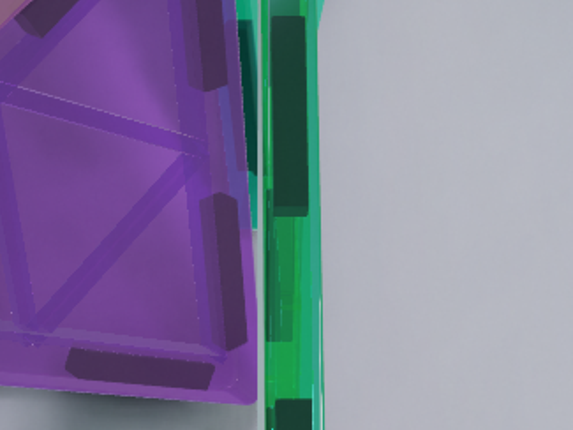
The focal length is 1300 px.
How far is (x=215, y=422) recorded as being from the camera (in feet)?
0.54

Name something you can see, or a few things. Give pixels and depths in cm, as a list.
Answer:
- green triangle tile [288,168]: 12.3 cm

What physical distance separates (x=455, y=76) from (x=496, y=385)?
55 mm

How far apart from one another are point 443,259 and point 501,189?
0.083 ft

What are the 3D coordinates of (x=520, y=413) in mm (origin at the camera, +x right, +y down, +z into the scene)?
(39, 33, 215)

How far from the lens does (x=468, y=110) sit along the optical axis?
0.23 meters

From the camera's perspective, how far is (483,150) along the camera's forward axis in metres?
0.23

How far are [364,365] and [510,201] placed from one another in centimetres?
5.6

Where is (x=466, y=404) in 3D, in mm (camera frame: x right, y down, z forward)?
(29, 30, 205)

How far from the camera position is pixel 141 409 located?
0.514 feet

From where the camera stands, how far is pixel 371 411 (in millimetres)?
187

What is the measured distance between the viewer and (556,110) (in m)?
0.25

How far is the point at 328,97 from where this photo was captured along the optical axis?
0.656ft

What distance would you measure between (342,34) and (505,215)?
46 mm

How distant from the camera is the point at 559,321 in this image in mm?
232
